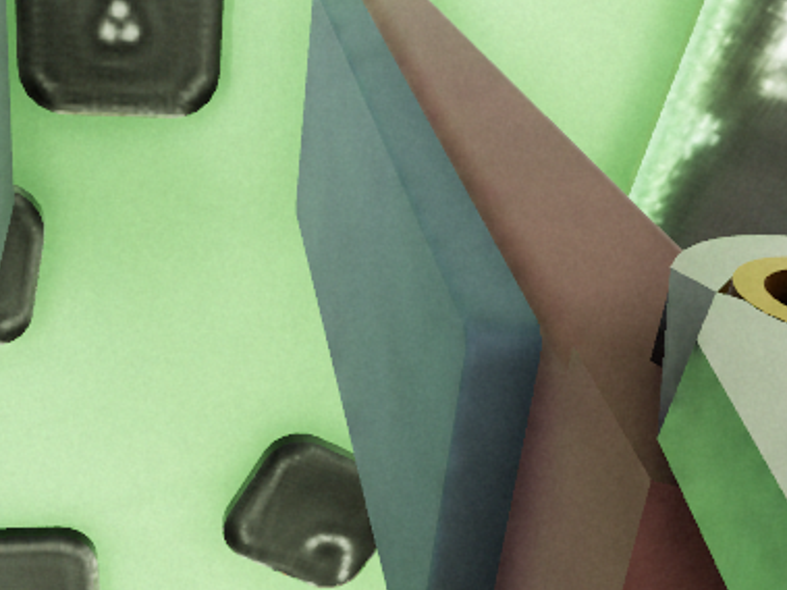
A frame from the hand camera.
How much should the end effector move right or left, up or down, and forward or back to get to the small keycap located at <289, 514>? Answer: Travel 1.3 centimetres right, 4.5 centimetres down and 0.6 centimetres forward.
Estimate how far from the lens the surface at <98, 57> is. Answer: Maybe 10.9 centimetres.
How much higher or lower than the tool line is the surface at <98, 57>, as seen by the wrist camera? Answer: Offset is 0.2 centimetres up.
